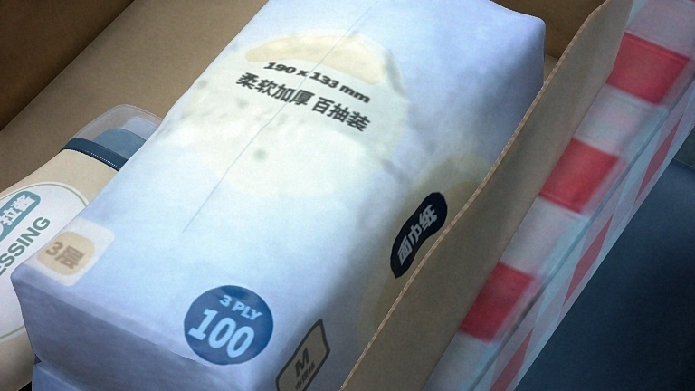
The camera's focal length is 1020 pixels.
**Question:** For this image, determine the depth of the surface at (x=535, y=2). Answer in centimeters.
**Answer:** That's 49.8 centimeters.

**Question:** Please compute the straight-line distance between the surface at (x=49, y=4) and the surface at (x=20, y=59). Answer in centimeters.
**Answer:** Roughly 3.1 centimeters in a straight line.

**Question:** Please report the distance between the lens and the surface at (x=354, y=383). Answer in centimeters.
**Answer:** Somewhere near 30.4 centimeters.

